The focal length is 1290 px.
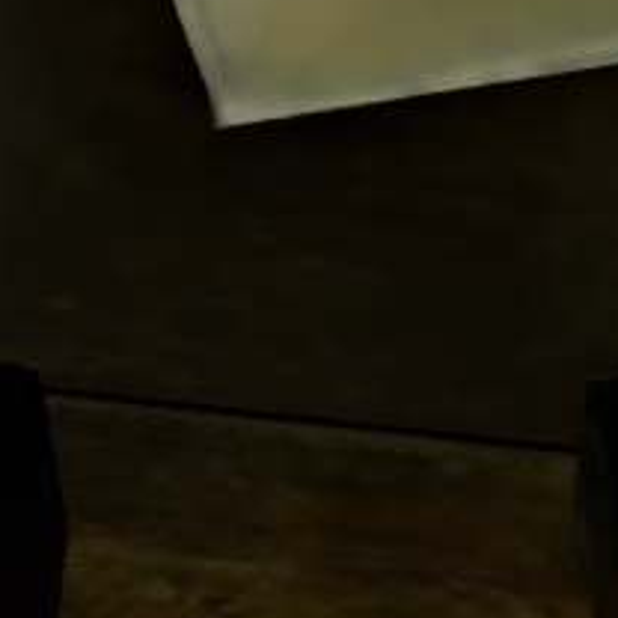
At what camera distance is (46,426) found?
114mm

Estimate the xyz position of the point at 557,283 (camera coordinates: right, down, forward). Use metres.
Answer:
(0.052, -0.005, 0.268)

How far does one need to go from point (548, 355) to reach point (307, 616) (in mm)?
89

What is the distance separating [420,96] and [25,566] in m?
0.164

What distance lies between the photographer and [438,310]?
0.271 m

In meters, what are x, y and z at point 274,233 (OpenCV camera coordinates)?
(-0.007, -0.015, 0.264)

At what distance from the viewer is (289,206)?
26.2 cm

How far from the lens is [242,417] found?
283 millimetres

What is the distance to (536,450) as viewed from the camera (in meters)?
0.286

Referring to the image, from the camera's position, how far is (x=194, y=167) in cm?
25.9

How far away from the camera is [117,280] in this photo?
0.269m

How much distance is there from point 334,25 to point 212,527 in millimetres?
120

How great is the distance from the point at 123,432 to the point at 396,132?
0.297ft

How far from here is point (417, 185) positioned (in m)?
0.260

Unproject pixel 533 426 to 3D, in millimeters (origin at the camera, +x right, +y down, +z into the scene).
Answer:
(50, 26, 283)

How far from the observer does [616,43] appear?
0.788 ft
